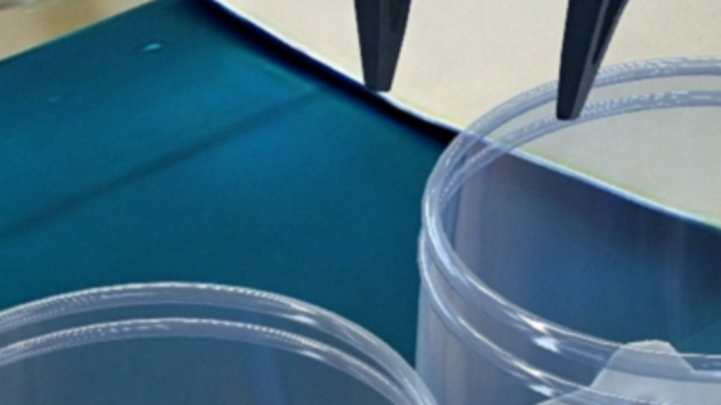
what depth is pixel (411, 193) at
(in millimeters)
868 mm.
What is the true 3D distance from pixel (186, 15) to pixel (70, 25) (millimeters)?
233 mm.
Tell me the distance from the viewpoint to pixel (70, 25). (in millimeters)
1241 mm.
